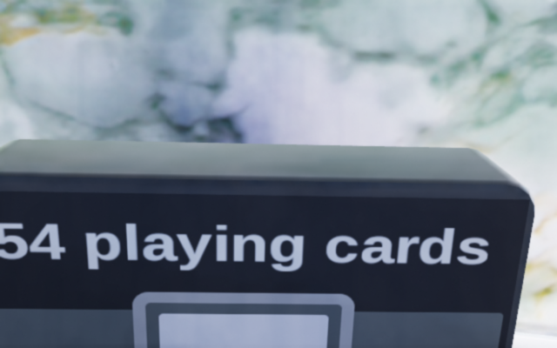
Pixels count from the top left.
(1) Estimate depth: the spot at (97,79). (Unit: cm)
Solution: 14.6 centimetres
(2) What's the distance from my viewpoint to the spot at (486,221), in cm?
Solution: 7.3 centimetres
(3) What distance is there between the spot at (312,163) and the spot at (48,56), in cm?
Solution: 9.3 centimetres
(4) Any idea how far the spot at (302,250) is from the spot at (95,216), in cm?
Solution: 2.5 centimetres
